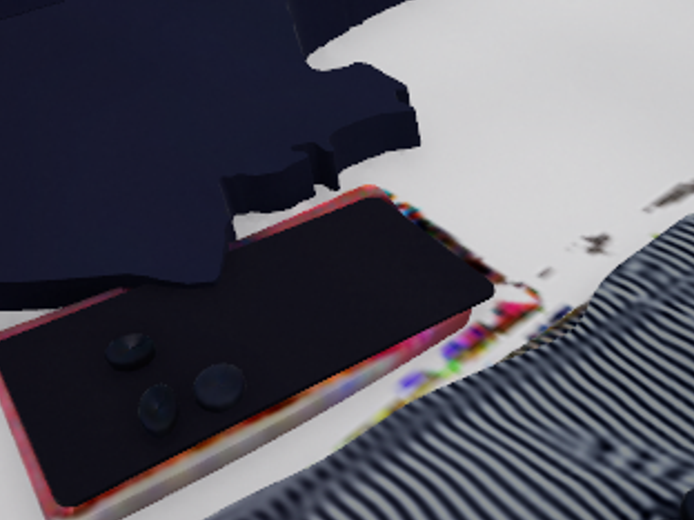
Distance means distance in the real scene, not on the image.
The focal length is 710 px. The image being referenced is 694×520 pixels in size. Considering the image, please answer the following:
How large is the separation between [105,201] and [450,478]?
150 mm

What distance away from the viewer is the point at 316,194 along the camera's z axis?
28.8 centimetres

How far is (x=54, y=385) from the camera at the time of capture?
19.7 cm

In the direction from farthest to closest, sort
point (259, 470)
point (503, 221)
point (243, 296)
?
point (503, 221) → point (243, 296) → point (259, 470)

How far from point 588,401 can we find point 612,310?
4.1 centimetres

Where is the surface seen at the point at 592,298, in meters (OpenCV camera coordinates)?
(0.080, 0.013, 0.243)

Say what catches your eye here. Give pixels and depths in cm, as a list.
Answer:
- navy jacket (38,212): 23.9 cm
- phone (319,298): 23.0 cm

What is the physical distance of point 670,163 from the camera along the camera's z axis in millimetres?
317

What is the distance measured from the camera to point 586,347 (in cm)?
22.7

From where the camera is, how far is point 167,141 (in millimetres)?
272

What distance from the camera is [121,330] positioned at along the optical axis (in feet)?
0.703

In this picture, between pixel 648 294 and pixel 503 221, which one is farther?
pixel 503 221

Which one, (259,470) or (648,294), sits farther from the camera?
(648,294)

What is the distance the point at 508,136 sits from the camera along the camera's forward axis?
1.070 feet

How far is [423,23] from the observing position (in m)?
0.407

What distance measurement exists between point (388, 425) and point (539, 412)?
0.144ft

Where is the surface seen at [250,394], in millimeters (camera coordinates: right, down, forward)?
(-28, 39, 200)

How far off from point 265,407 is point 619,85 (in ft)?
0.853
